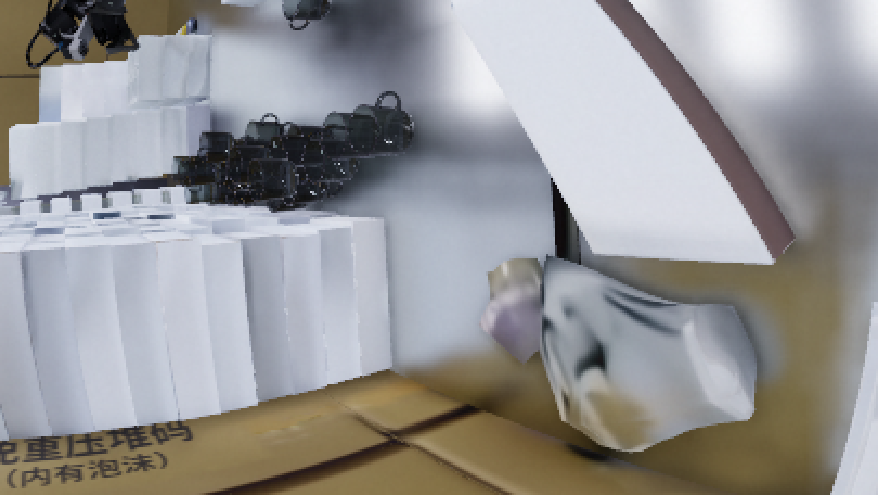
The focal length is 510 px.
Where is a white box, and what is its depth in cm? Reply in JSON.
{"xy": [642, 196], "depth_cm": 24.7}
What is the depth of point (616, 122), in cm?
25.8
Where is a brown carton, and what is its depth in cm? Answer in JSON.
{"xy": [68, 483], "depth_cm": 28.4}
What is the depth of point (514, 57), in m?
0.311
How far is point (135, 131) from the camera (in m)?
0.992
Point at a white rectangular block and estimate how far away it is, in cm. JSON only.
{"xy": [256, 289], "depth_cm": 48.6}
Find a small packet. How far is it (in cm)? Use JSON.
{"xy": [521, 296], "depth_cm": 41.4}
